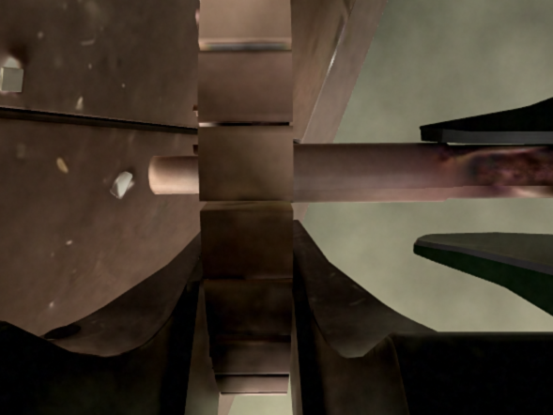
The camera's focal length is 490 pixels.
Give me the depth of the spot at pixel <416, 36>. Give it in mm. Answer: 524 mm.
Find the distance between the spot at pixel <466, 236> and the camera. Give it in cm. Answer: 15.5 cm.
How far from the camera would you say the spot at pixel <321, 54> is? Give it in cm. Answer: 43.7 cm.
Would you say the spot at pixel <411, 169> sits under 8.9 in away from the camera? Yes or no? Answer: Yes.
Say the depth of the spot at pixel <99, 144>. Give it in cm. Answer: 24.4 cm.
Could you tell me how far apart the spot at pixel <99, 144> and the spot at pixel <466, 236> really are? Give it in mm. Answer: 178 mm.
